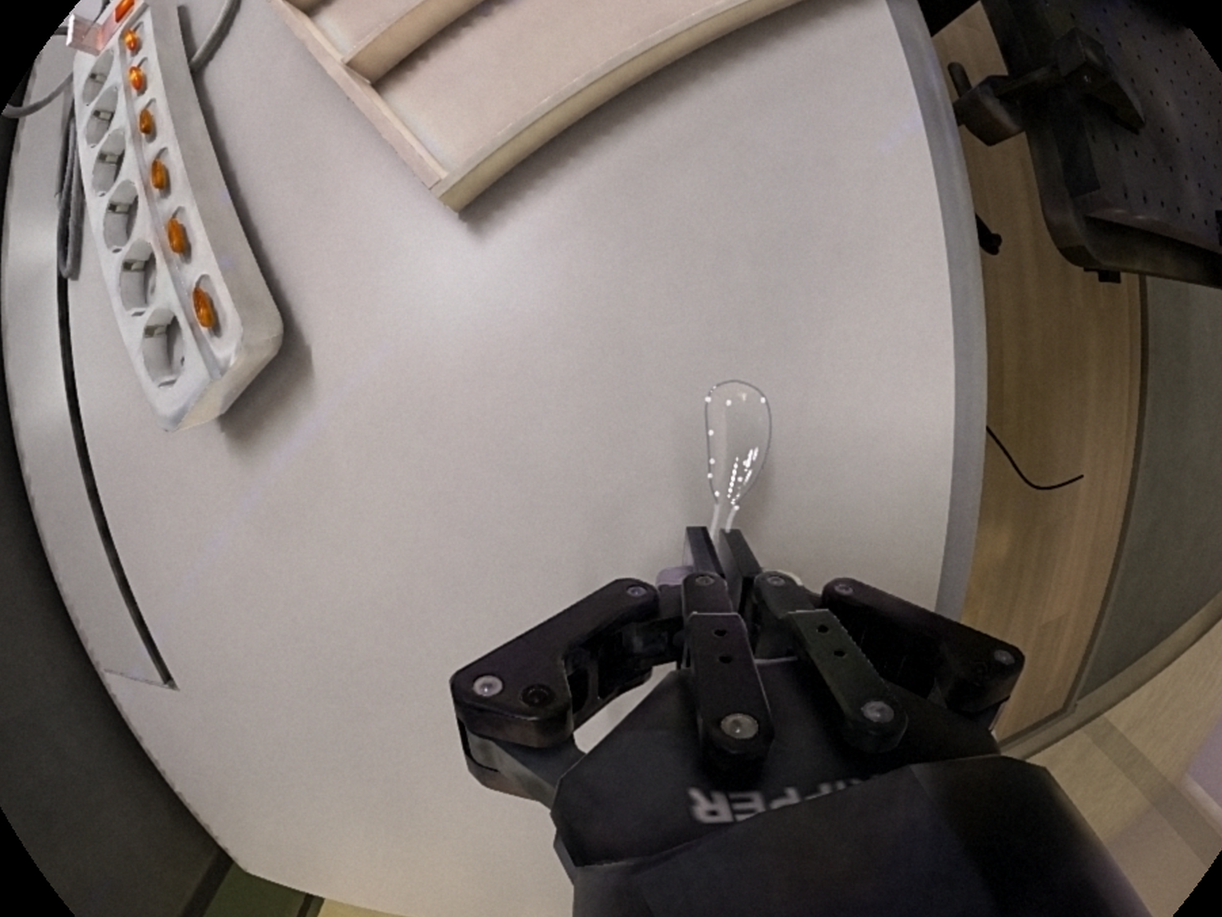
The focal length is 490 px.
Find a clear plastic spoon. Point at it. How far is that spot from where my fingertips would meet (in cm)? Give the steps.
Where the fingertips would meet: pixel (709, 554), depth ≈ 17.2 cm
Clear plastic spoon: pixel (738, 442), depth ≈ 16.0 cm
Forward = object depth − fingertip depth = 16.0 − 17.2 = -1.2 cm
Right of the fingertips ≈ 0.8 cm
Down from the fingertips ≈ -3.9 cm
Distance = √(forward² + right² + down²) = √((-1.2)² + 0.8² + (-3.9)²) = 4.2 cm
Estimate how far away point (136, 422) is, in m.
0.201
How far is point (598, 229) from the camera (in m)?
0.191
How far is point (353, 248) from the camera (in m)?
0.188
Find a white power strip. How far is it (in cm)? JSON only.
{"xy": [178, 267], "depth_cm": 14.6}
